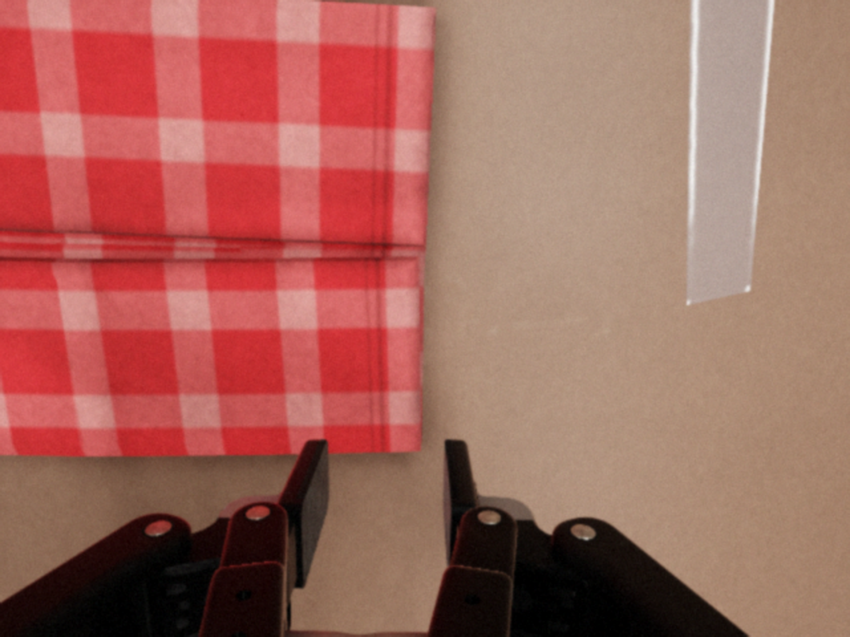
need to line up on the spot at pixel (324, 102), how much each way
Report lengths in centimetres. A rough figure will do. Digits only. Use signs: + is right and up.
(-2, 11)

How should the TCP move, along its own three axes, to reach the spot at pixel (599, 343)? Report lengths in centimetres. A rough figure will do. Digits only. Count right and up and forward as positive.
(8, 2, 6)

Please find the distance between the spot at pixel (388, 141) and the gripper's fingertips. Report lengths in centimetres. A rough figure will do. Digits only.
11

The spot at pixel (324, 102) — how far ahead of the fingertips along the approach axis? Report lengths in centimetres. A rough figure will do. Digits only.
5

